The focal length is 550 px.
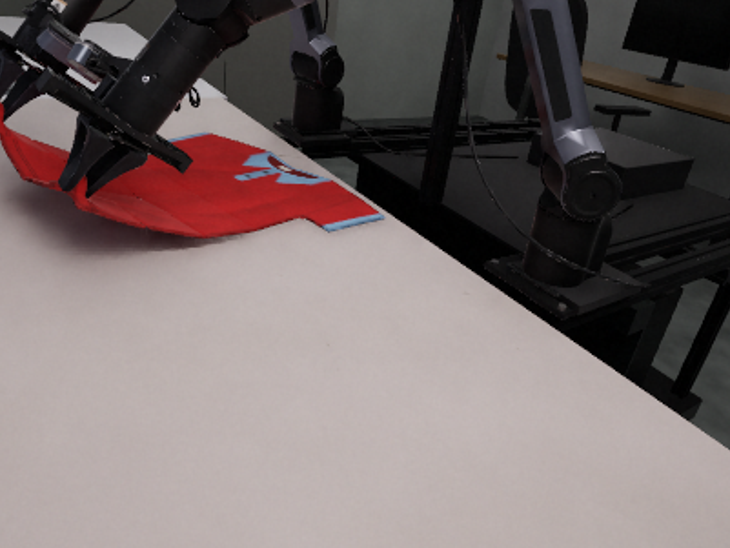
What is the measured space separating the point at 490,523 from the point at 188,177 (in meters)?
0.650

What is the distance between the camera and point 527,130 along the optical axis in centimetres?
137.9

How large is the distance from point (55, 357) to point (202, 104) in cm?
88.9

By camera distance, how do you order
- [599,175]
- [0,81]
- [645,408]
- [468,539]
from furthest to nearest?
1. [0,81]
2. [599,175]
3. [645,408]
4. [468,539]

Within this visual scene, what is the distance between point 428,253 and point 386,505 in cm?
38.7

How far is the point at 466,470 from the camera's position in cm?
42.6

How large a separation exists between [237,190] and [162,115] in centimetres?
28.4

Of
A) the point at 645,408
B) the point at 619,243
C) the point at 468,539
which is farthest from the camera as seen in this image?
the point at 619,243

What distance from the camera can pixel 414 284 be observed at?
65.0cm

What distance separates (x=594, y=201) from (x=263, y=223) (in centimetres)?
41.1

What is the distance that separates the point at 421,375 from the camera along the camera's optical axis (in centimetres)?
51.2

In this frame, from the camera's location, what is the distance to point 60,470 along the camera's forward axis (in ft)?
1.256

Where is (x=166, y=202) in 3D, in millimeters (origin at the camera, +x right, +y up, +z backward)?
(-265, 97, -727)

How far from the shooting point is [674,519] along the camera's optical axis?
0.412 metres

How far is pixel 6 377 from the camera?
44.6 cm

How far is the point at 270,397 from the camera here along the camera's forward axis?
0.464 m

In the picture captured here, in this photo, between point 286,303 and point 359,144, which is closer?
point 286,303

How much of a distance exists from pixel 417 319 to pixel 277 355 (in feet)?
0.524

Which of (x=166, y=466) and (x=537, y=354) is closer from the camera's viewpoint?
(x=166, y=466)

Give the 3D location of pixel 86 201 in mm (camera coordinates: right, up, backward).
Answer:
(-274, 73, -537)

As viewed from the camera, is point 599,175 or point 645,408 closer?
point 645,408

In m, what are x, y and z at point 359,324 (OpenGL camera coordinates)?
(-0.005, -0.050, -0.568)

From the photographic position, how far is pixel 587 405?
0.507m
